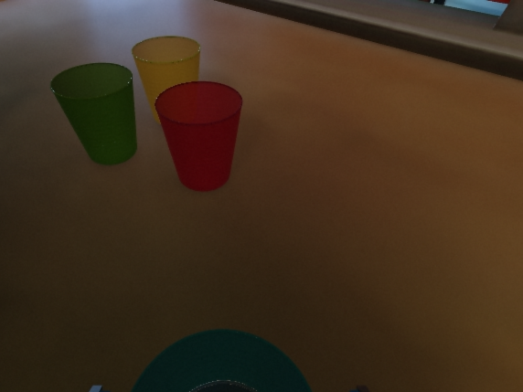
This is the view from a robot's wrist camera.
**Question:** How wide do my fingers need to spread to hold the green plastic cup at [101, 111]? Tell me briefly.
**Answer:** About 6.3 cm.

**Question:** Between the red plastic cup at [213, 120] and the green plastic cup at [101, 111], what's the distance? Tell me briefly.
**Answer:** That's roughly 10.4 cm.

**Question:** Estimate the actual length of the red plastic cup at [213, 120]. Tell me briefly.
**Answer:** Around 9.8 cm, longest side.

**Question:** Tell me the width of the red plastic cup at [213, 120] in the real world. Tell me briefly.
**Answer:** About 6.4 cm.

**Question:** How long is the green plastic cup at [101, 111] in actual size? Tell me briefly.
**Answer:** I make the green plastic cup at [101, 111] about 10.0 cm.

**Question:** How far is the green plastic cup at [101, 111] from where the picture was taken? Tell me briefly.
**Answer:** Its depth is about 31.2 cm.

